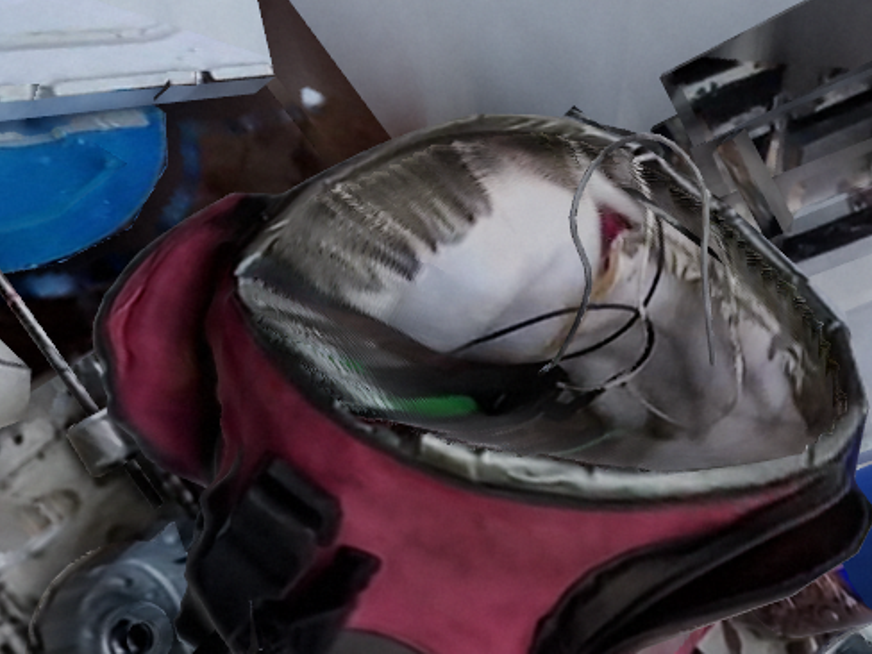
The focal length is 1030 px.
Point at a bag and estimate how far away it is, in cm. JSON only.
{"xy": [662, 440], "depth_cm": 60.1}
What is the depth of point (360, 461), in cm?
39.7
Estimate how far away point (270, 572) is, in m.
0.41
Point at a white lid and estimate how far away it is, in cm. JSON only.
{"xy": [16, 36], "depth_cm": 55.8}
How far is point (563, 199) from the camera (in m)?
0.63
